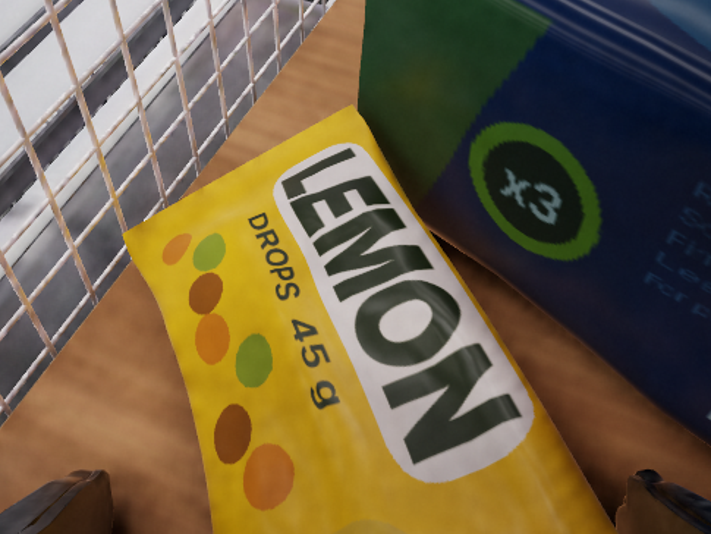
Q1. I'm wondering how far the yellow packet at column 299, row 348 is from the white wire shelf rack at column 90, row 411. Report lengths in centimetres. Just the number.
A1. 4.9

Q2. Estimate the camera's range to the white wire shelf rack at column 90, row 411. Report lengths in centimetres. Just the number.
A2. 13.6

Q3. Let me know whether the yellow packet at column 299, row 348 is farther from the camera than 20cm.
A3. no

